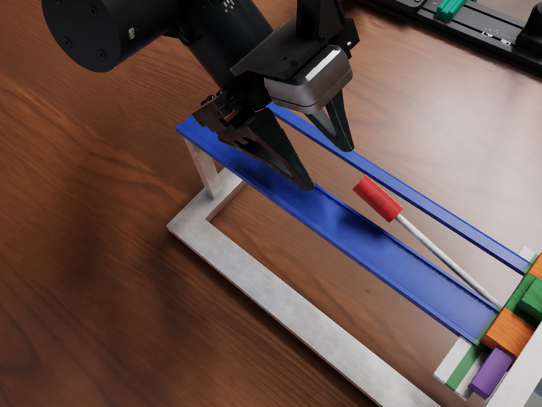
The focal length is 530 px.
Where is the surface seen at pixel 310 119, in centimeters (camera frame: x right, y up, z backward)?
(3.2, 6.8, -43.0)

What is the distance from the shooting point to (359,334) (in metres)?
0.548

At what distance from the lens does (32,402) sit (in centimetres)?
55.0

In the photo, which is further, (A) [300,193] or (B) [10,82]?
(B) [10,82]

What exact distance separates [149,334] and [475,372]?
0.339m

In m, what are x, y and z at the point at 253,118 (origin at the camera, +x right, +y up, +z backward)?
(-0.012, 0.058, -0.360)

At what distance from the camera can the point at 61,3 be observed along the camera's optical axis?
0.983ft

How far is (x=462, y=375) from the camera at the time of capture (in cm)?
37.8

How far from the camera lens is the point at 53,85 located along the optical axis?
2.480ft

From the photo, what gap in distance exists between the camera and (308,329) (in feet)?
1.771

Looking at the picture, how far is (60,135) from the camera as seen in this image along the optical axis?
712 millimetres

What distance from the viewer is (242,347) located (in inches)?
21.81

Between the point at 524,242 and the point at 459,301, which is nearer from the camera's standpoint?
the point at 459,301

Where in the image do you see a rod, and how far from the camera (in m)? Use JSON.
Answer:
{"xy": [386, 207], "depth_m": 0.416}

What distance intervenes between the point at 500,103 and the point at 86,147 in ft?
1.764

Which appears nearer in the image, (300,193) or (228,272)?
(300,193)

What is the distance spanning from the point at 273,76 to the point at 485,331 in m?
0.245

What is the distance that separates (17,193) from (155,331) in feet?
0.887
